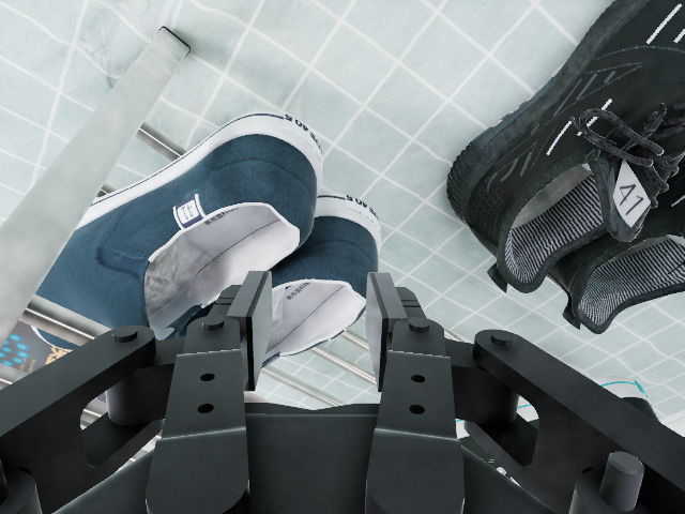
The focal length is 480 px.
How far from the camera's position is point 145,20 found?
31.4 centimetres

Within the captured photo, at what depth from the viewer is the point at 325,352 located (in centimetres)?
44.5

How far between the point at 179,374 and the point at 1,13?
35.1cm

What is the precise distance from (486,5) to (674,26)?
0.107 metres

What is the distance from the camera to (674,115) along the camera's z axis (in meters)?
0.277

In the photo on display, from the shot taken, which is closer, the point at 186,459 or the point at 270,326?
the point at 186,459

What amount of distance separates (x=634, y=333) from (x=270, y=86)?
474mm

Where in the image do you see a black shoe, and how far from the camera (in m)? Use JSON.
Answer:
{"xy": [614, 85], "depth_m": 0.289}

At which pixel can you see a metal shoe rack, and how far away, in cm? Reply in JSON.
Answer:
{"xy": [48, 217], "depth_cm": 18.2}

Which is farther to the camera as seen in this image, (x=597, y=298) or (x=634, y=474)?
(x=597, y=298)

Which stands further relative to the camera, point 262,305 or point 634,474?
point 262,305

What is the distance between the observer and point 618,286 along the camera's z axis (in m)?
0.392

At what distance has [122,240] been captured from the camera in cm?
28.6

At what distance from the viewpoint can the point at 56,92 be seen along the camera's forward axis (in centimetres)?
35.0

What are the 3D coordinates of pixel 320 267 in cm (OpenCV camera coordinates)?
(-1.3, 0.6, 27.4)

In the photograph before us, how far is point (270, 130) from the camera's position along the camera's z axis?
0.262m

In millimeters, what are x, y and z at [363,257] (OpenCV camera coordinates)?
(12, 0, 284)

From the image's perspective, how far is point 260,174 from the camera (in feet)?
0.784

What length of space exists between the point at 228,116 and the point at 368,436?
32.4 cm
